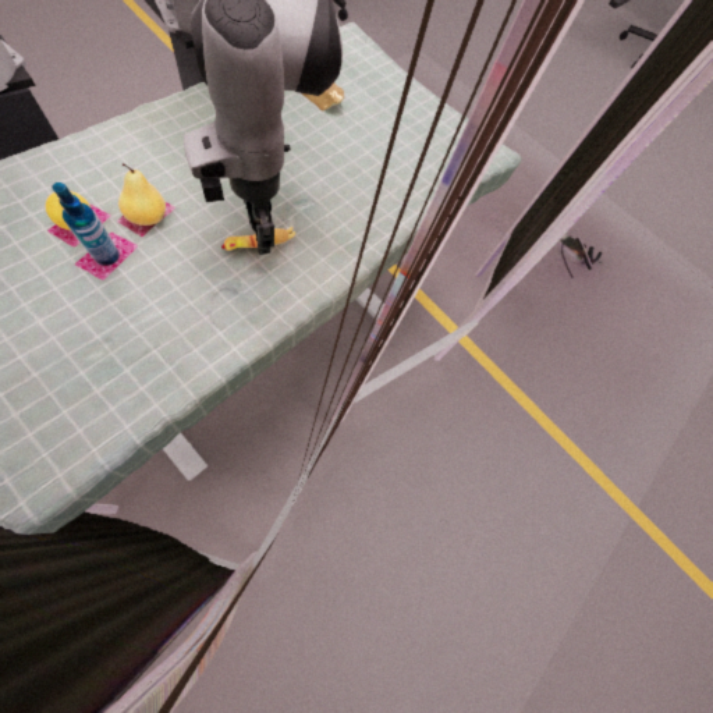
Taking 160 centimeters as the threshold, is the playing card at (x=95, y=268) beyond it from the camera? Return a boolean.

false

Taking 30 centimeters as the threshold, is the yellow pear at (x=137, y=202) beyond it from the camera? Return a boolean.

true

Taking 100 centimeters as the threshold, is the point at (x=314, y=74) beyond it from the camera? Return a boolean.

false

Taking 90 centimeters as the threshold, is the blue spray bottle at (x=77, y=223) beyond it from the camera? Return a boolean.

false

